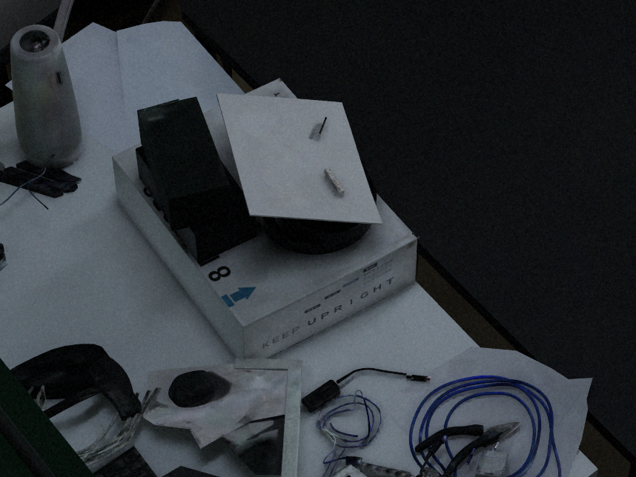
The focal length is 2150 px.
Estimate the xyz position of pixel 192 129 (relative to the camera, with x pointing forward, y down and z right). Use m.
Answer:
(3.402, -0.171, -0.198)

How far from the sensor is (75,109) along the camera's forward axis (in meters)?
3.64

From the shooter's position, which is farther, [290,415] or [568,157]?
[568,157]

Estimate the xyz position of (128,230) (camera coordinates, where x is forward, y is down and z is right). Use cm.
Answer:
(361.8, -1.3, -31.8)

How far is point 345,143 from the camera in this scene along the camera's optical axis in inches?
137.82

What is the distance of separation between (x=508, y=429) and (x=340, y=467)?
0.27 m

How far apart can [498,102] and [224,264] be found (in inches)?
24.83

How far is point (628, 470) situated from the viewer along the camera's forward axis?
4.14m

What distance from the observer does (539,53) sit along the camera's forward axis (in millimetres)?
3822

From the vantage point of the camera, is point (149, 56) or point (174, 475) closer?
point (174, 475)

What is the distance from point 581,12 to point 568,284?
62.3 cm

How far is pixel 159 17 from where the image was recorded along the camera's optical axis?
16.172ft

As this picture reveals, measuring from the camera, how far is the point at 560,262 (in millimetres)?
3525

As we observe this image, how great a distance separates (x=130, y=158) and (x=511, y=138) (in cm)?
65.7

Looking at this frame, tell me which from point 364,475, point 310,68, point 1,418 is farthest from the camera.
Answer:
point 310,68

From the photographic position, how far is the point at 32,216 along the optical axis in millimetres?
3641

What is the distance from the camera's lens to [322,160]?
135.84 inches
